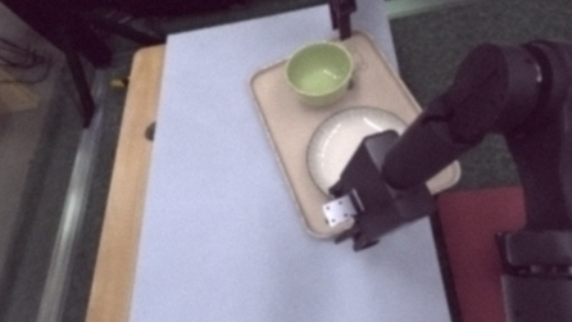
width of the green ceramic bowl: 12.6 centimeters
viewer distance to the green ceramic bowl: 73.2 centimeters
